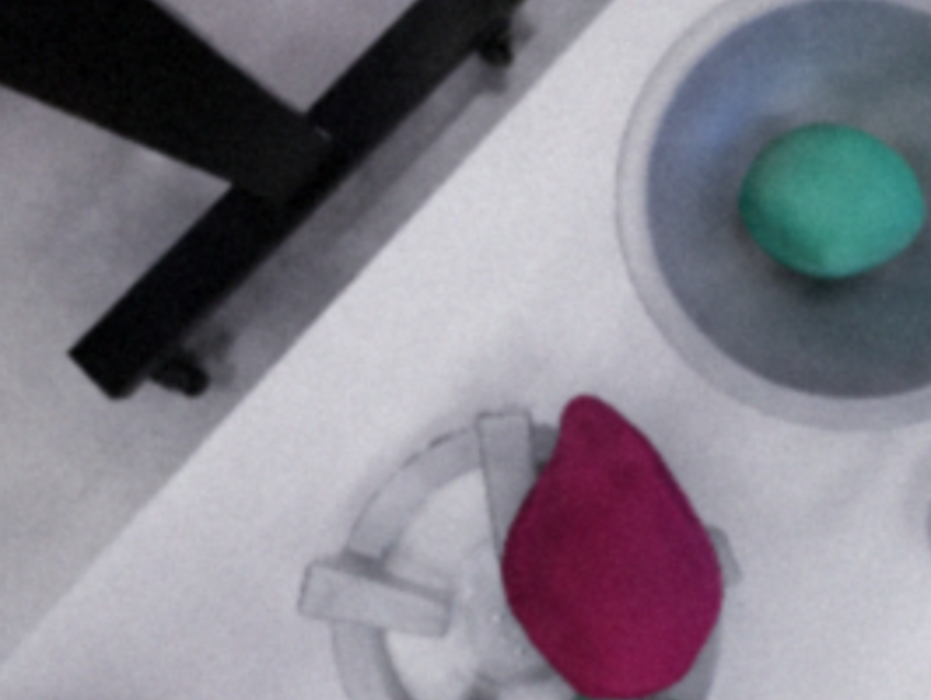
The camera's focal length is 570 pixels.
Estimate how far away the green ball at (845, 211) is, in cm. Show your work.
Actual span: about 6.6 cm
Edges: (759, 154), (906, 251)
Span in pixels = sqrt((906 - 759)^2 + (251 - 154)^2) = 176 px
Distance = focal length * actual span / span in pixels = 570 * 6.6 / 176 = 21.4 cm
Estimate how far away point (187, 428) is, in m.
0.647
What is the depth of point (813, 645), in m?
0.199
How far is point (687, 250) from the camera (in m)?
0.253
